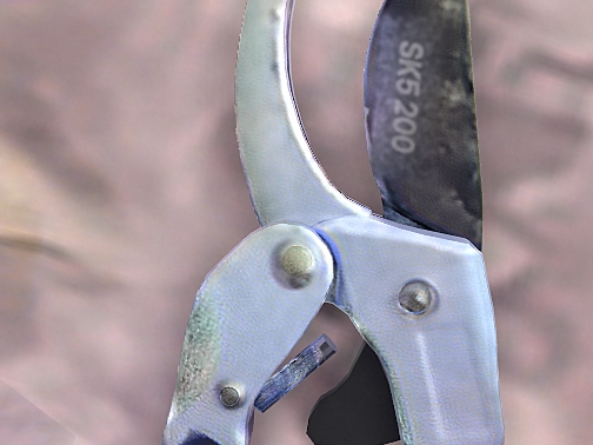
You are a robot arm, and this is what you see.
Find out if the spot at x=406, y=85 is farther than 30 cm from the camera

no

Estimate the camera's range to the spot at x=451, y=234.

approx. 11.4 cm

From the camera, how far is the spot at x=285, y=77?

approx. 11.1 cm

is the camera less than 20 cm away from the spot at x=265, y=398

yes

Estimate how far from the lens the spot at x=379, y=346 is.

approx. 11.1 cm

What is the distance between the camera and the spot at x=414, y=35?

approx. 11.2 cm

Please tell me the depth of the spot at x=250, y=413 as seen from the camera.

approx. 11.7 cm

